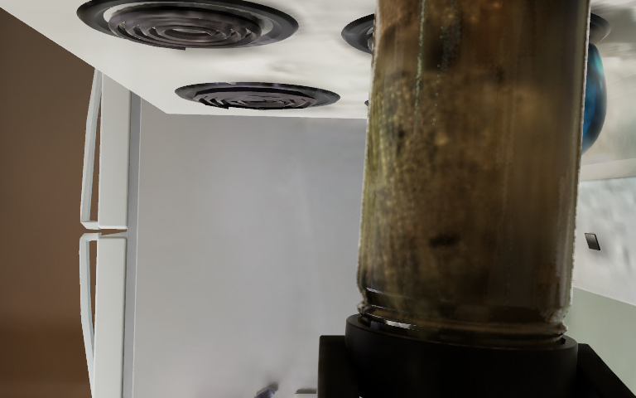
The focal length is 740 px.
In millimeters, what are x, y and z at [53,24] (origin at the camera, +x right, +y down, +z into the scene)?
(-223, -147, 627)

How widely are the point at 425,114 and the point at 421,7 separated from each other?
0.067 feet

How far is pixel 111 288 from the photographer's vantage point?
51.16 inches

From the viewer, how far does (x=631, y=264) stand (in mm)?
717

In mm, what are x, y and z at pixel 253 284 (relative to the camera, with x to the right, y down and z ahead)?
(-112, 150, 1302)

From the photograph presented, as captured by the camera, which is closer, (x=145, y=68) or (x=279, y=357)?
(x=145, y=68)

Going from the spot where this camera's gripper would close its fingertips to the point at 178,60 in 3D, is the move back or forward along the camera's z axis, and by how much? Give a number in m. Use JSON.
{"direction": "forward", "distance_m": 0.608}

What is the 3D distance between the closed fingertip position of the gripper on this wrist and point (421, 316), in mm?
33

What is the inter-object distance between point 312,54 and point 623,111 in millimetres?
336

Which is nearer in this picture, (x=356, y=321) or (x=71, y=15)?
(x=356, y=321)

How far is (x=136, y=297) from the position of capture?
4.264ft

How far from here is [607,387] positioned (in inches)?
5.47

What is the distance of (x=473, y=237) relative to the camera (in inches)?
5.32

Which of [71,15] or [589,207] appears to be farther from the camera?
[589,207]

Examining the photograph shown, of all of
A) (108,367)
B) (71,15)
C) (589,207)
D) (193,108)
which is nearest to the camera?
(71,15)

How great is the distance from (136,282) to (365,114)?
495 mm

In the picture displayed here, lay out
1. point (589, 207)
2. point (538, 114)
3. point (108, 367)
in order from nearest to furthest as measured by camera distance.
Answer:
point (538, 114), point (589, 207), point (108, 367)

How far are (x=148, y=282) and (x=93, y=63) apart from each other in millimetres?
580

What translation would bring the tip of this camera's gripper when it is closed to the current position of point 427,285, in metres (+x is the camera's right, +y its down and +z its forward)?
(-0.009, -0.024, -0.028)

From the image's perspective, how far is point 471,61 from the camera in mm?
136

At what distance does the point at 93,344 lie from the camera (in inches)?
52.23

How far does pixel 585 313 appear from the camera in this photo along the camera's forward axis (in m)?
1.25

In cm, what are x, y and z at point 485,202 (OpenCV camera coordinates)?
(3.1, 0.1, 13.5)

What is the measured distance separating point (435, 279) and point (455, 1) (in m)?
0.05

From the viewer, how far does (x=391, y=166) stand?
0.14m

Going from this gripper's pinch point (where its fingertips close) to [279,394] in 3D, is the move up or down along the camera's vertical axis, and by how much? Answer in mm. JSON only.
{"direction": "down", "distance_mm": 302}

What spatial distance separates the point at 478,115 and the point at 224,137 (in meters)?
1.19
